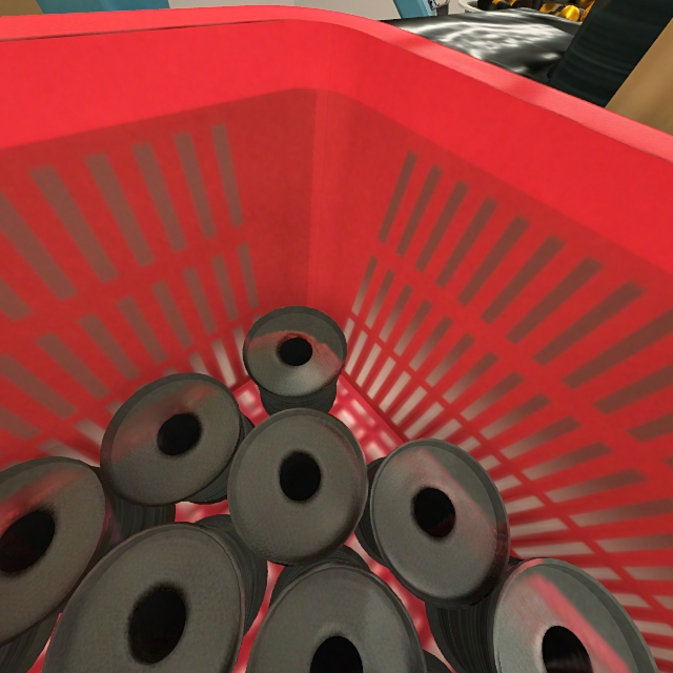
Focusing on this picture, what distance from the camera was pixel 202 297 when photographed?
70 mm

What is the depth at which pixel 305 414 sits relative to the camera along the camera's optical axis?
2.65 inches

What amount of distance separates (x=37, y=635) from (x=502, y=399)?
12.1cm

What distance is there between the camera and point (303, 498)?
8.3 cm

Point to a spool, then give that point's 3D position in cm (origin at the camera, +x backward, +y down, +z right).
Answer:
(194, 420), at (-7.0, 2.2, -3.7)

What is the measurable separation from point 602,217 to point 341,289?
6.0cm

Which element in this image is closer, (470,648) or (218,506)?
(470,648)

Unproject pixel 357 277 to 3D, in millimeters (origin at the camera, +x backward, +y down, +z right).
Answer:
(-79, -17, 6)

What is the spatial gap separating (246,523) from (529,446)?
0.211ft

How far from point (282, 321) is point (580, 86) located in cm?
9.3

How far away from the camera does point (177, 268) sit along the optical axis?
61 mm

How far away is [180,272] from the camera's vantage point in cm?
6.2

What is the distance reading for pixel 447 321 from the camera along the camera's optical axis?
6.4cm

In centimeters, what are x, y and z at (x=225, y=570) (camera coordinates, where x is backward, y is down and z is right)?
(-5.1, 4.4, -2.1)

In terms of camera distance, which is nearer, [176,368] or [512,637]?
[512,637]

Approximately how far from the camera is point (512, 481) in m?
0.07

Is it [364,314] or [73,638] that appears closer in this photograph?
[73,638]

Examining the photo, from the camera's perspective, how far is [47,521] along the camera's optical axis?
59 millimetres
